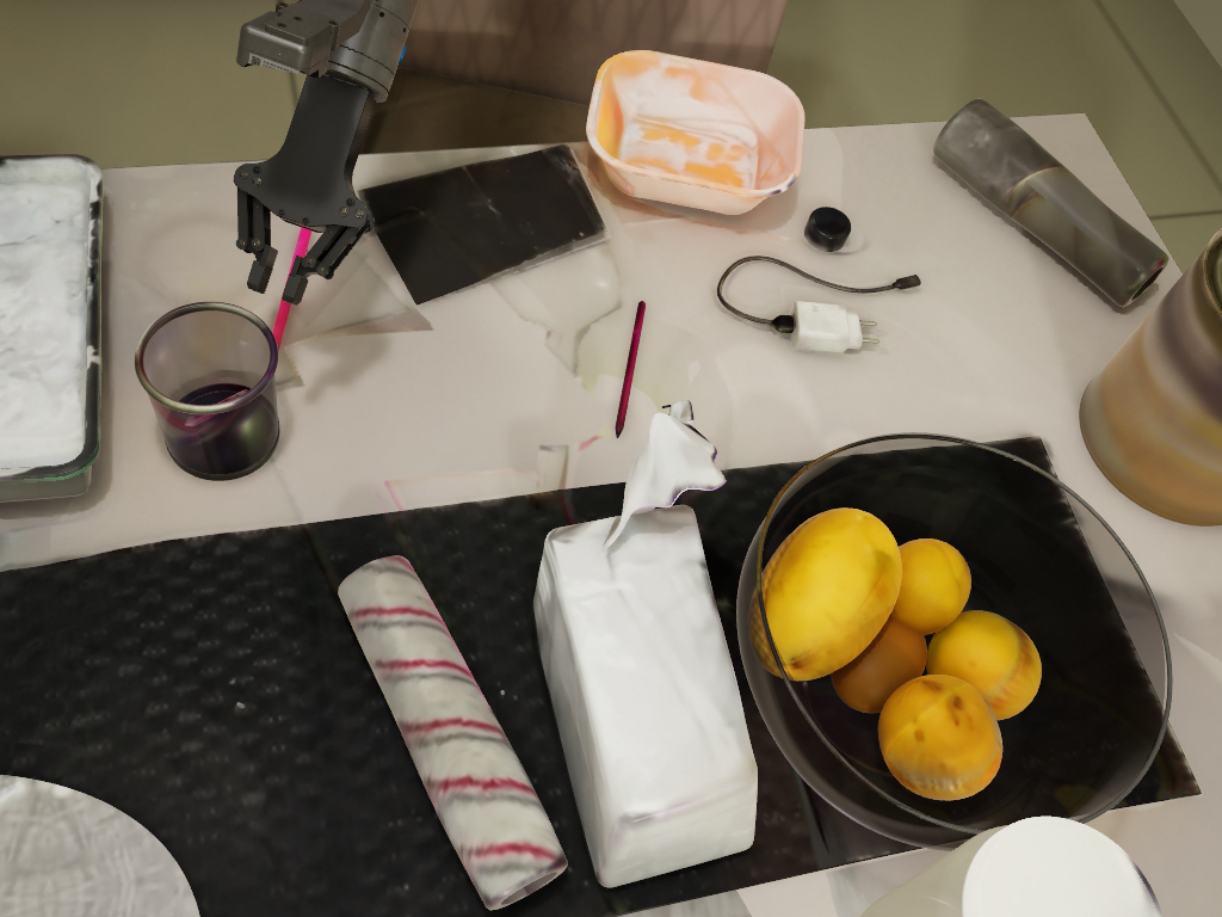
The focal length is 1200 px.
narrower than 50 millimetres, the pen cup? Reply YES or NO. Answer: NO
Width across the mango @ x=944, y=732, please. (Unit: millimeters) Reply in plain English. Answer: The mango @ x=944, y=732 is roughly 78 millimetres across.
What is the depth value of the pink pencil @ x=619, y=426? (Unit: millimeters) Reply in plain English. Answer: The depth of the pink pencil @ x=619, y=426 is 944 millimetres.
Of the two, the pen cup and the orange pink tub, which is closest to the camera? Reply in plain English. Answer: Measured from the camera, the closer of the pen cup and the orange pink tub is the pen cup.
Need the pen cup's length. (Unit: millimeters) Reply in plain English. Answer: The longest measurement of the pen cup is around 128 millimetres.
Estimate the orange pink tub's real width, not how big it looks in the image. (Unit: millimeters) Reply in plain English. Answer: Edge to edge, the orange pink tub spans 192 millimetres.
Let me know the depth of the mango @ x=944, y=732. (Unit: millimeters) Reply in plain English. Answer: Measured from the camera, the mango @ x=944, y=732 is 762 millimetres away.
